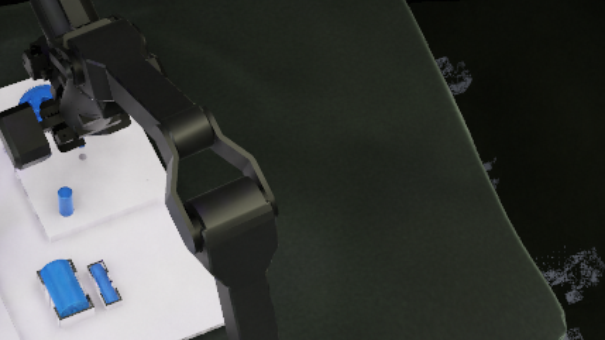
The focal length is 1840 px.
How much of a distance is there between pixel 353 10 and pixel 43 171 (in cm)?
43.8

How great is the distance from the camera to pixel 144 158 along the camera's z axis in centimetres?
205.5

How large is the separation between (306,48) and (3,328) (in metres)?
0.51

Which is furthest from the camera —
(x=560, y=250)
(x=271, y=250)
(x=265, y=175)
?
(x=560, y=250)

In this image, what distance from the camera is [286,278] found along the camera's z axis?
200.2cm

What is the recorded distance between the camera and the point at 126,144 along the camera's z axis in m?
2.06

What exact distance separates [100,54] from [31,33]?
0.47m

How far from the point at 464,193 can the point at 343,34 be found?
26.0cm

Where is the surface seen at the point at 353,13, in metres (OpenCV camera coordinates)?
(0.061, -0.188, 2.216)

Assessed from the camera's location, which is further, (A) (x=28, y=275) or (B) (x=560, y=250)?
(B) (x=560, y=250)

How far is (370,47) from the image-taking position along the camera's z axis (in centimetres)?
218.9

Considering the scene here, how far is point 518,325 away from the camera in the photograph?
1989 mm

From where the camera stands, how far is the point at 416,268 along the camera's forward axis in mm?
2019

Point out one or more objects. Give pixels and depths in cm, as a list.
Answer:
- thin blue rod (100, 277): 196.5 cm
- large blue cylinder (59, 274): 194.2 cm

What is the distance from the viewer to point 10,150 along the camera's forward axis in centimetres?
189.1

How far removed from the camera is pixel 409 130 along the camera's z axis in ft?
6.97

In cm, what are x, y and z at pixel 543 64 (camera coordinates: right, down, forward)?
(40.2, -17.6, 307.7)

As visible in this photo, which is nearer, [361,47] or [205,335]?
[205,335]
